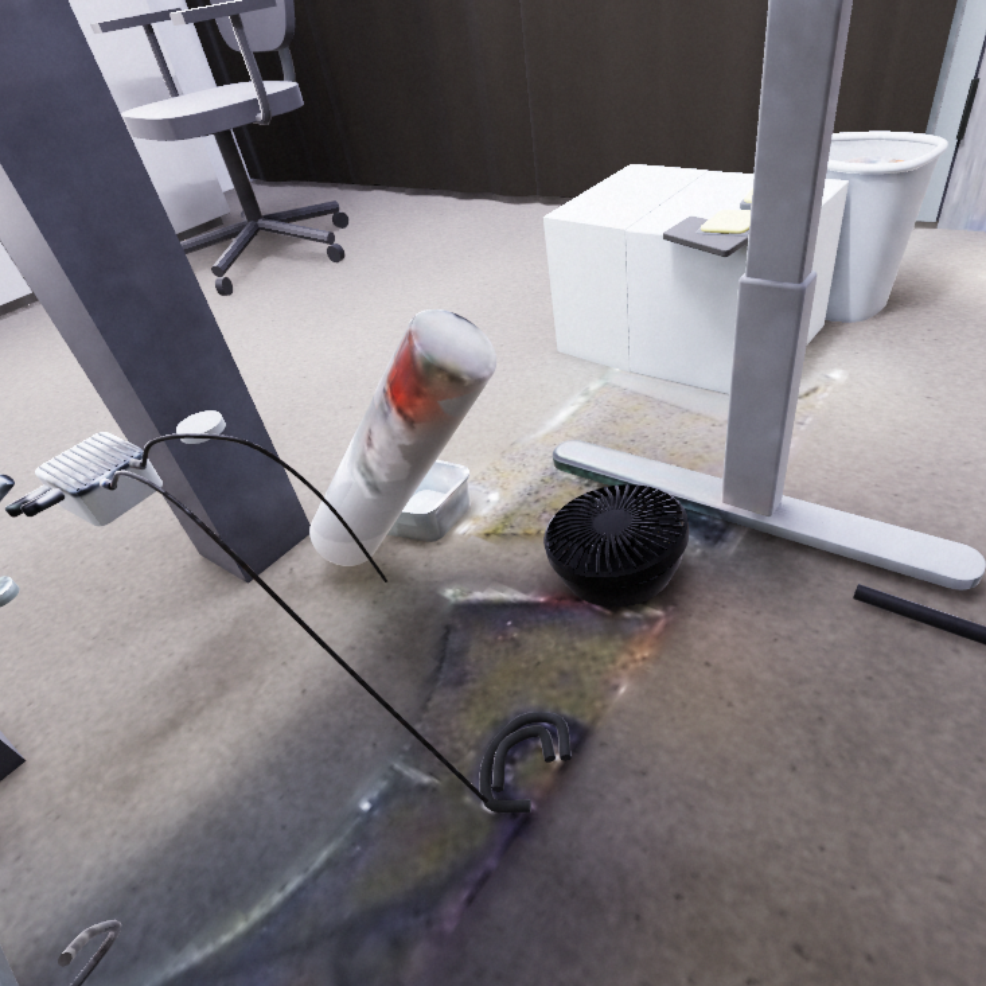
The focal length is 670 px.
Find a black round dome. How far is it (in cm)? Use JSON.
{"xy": [634, 534], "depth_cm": 91.9}
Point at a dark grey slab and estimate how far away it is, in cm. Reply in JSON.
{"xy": [709, 237], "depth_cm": 111.8}
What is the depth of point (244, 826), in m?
0.774
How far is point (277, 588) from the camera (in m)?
1.068
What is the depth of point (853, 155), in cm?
142.8
